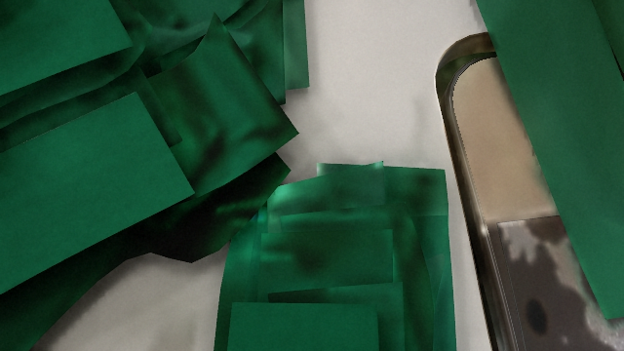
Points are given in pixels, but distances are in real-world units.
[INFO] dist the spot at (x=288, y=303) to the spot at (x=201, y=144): 5.4 centimetres.
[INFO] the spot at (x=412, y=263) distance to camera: 21.0 centimetres.
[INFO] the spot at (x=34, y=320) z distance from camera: 19.9 centimetres.
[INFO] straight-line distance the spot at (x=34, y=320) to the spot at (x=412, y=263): 11.1 centimetres.
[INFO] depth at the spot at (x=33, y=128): 20.6 centimetres.
